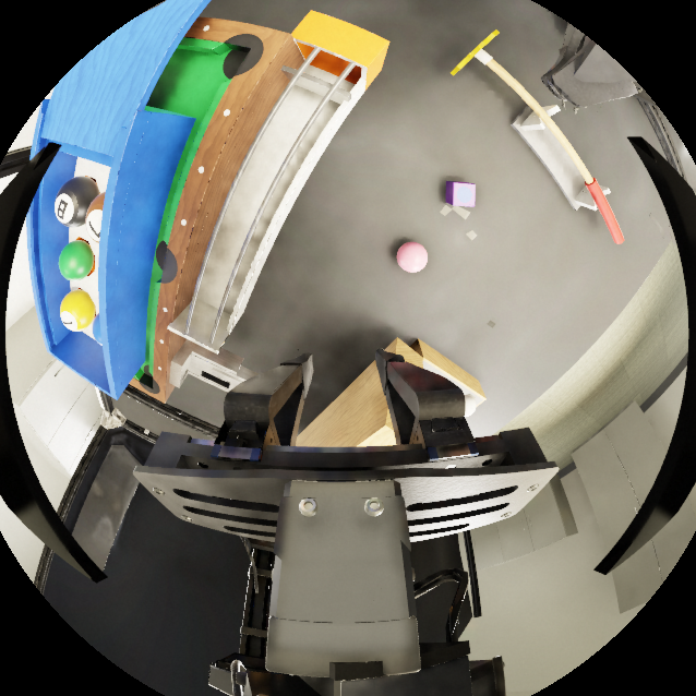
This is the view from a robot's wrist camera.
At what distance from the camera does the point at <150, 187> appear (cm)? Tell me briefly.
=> It's about 9.4cm away.
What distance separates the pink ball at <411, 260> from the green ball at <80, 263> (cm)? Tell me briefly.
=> It comes to 26.9cm.
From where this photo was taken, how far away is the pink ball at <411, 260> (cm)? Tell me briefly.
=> Estimated at 23.4cm.
